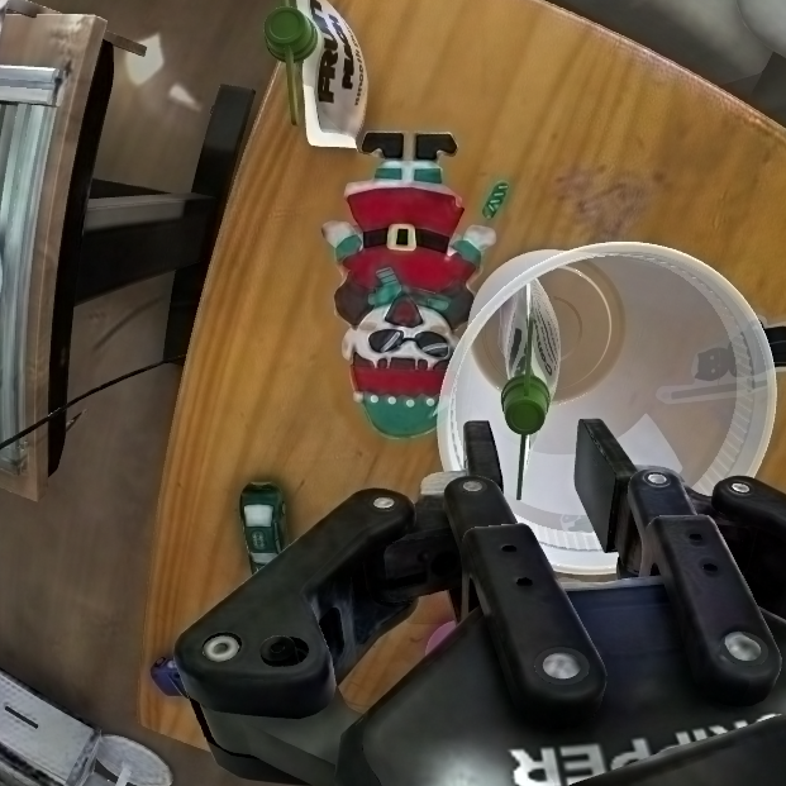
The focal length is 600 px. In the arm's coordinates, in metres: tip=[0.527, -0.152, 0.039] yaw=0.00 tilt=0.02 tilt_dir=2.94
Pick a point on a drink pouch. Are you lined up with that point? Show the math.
Drink pouch: pixel (333, 125)
Where the gripper would land: (519, 417)
Offset right in the image ≈ -0.066 m
Offset up in the image ≈ 0.099 m
Image right, in the arm's axes = (cos(yaw), sin(yaw)) = (cos(0.00), sin(0.00)) = (1.000, 0.000)
Image up, in the arm's axes = (-sin(yaw), cos(yaw)) = (0.000, 1.000)
Move = offset right · image right + offset up · image up = -0.066 · (1.000, 0.000) + 0.099 · (0.000, 1.000) = (-0.066, 0.099) m
New position = tip + move = (0.527, -0.152) + (-0.066, 0.099) = (0.461, -0.053) m
Length of the move = √((-0.066)² + 0.099²) = 0.119 m
Lined up (within 0.02 m)? 0.119 ≥ 0.02, so no
